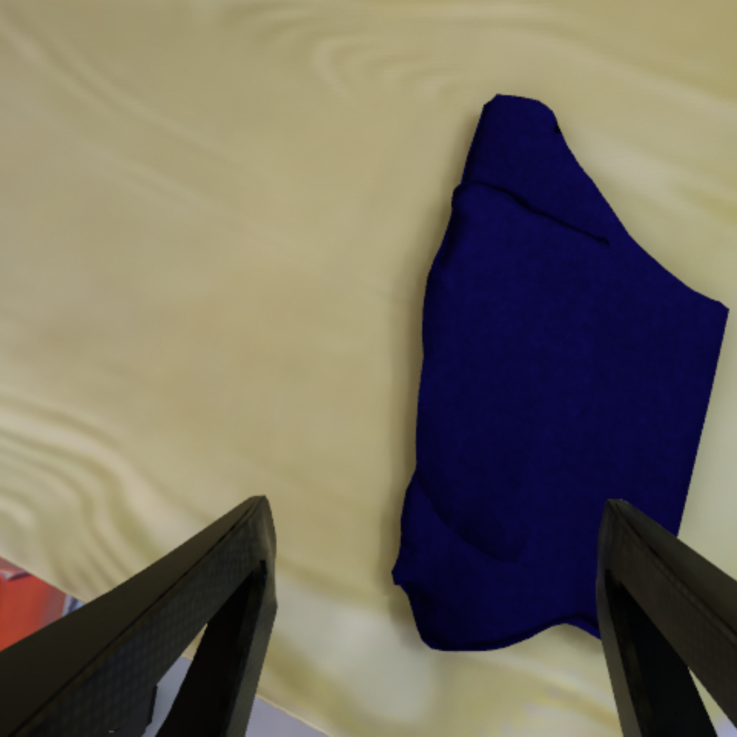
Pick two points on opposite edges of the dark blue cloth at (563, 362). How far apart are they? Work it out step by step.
Real span: about 13.9 cm
Edge pixels: (501, 647), (600, 193)
Apparent span = sqrt((600 - 501)^2 + (647 - 193)^2) = 465 px
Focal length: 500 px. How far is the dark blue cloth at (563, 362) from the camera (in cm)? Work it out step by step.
Distance from the camera = focal length * real span / apparent span = 500 * 13.9 / 465 = 14.9 cm
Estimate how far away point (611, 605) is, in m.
0.086
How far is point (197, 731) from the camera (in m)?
0.077
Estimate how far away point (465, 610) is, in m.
0.137
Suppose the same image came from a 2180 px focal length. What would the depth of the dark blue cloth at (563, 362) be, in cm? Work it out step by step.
Distance from the camera = focal length * real span / apparent span = 2180 * 13.9 / 465 = 65.2 cm
